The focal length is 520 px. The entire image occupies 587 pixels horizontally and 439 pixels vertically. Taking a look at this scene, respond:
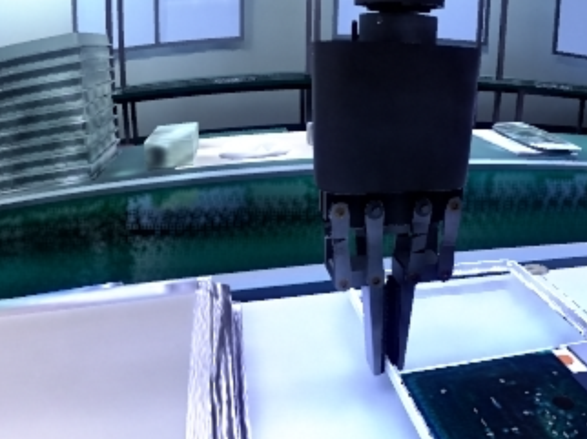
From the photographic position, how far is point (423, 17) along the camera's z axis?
24.5cm

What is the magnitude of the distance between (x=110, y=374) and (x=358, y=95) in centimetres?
23.2

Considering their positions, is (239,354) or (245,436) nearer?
(245,436)

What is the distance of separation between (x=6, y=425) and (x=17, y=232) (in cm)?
54.2

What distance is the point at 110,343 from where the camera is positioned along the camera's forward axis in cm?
35.5

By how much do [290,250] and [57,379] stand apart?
1.084 feet

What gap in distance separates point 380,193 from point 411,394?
120 millimetres

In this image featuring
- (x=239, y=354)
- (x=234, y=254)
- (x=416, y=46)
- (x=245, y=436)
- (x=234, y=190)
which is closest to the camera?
(x=416, y=46)

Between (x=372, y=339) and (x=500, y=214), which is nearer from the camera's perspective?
(x=372, y=339)

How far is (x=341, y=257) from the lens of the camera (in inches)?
11.30

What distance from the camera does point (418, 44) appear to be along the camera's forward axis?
24.8 cm

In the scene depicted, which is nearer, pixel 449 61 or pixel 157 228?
pixel 449 61

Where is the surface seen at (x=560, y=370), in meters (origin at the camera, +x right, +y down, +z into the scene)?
(0.174, 0.097, 0.296)

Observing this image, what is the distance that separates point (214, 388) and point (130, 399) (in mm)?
53

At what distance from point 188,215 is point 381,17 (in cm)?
53.6

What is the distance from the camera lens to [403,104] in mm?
258

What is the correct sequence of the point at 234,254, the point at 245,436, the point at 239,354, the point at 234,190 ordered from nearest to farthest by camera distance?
1. the point at 245,436
2. the point at 239,354
3. the point at 234,254
4. the point at 234,190

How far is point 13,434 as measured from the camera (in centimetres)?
26.2

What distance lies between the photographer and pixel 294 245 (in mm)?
611

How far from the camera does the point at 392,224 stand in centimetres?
29.0

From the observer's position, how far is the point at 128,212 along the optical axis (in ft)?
2.55

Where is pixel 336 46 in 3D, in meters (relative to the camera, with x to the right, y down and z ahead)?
(0.019, -0.086, 0.246)

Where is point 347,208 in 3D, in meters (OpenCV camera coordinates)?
(0.029, -0.006, 0.278)
